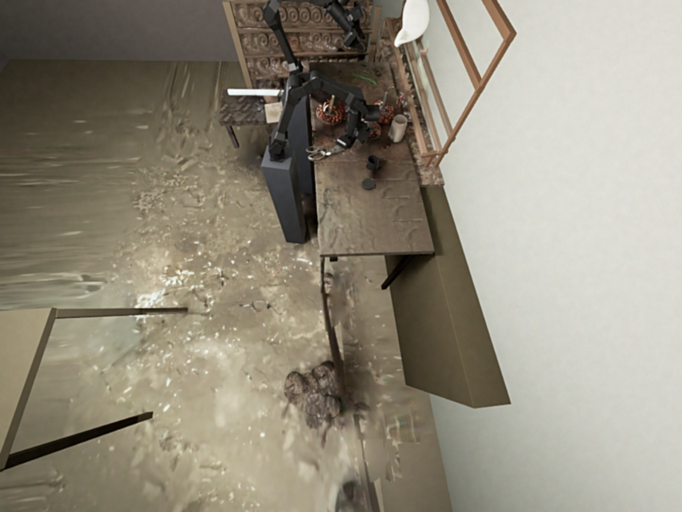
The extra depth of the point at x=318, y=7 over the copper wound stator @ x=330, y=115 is 0.5m.
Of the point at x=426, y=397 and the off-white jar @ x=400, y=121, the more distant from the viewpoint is the point at x=426, y=397.
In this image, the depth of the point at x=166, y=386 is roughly 1.6m.
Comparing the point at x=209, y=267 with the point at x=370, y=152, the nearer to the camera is the point at x=370, y=152.
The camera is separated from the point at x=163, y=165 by 2.3m.
